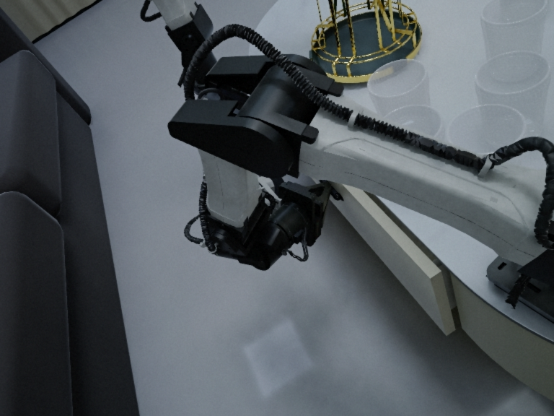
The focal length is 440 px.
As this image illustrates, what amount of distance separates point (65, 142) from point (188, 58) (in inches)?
34.82

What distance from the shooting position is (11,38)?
1.675 m

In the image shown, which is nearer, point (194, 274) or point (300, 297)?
point (300, 297)

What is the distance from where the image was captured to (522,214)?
310 millimetres

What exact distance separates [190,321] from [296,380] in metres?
0.330

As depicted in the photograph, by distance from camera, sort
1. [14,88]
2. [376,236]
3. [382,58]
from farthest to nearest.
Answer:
[14,88] → [382,58] → [376,236]

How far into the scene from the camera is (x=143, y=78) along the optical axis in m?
2.097

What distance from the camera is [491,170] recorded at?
327 millimetres

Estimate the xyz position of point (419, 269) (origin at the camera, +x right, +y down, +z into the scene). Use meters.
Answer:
(0.175, 0.075, 0.538)

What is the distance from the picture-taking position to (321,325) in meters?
0.935

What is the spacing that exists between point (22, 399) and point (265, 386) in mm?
447

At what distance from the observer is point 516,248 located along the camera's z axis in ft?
1.067

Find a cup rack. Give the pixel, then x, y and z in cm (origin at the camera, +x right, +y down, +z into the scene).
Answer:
(345, 52), at (12.8, -28.9, 81.5)

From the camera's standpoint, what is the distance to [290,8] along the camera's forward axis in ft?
3.501

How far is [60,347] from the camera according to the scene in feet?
2.546

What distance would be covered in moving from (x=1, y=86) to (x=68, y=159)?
0.334 meters

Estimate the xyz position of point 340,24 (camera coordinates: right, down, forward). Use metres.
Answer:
(0.126, -0.363, 0.866)

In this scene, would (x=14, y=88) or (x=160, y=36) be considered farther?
(x=160, y=36)
